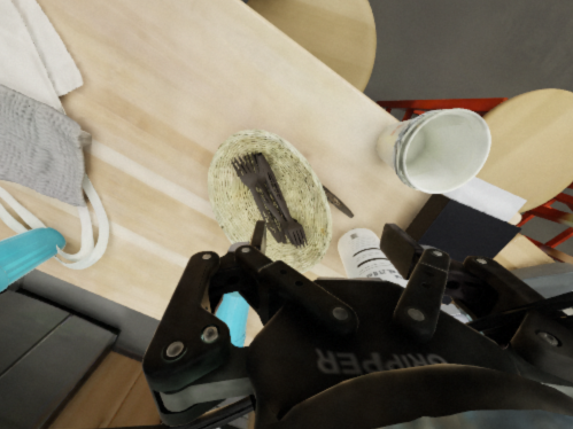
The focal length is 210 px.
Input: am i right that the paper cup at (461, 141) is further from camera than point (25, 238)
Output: No
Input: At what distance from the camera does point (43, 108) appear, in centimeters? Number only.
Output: 28.6
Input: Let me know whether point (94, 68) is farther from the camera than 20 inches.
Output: No
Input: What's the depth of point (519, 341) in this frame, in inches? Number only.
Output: 2.8
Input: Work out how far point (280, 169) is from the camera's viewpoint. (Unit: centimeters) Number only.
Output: 33.1
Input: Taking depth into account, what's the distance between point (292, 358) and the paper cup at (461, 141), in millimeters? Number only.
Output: 278
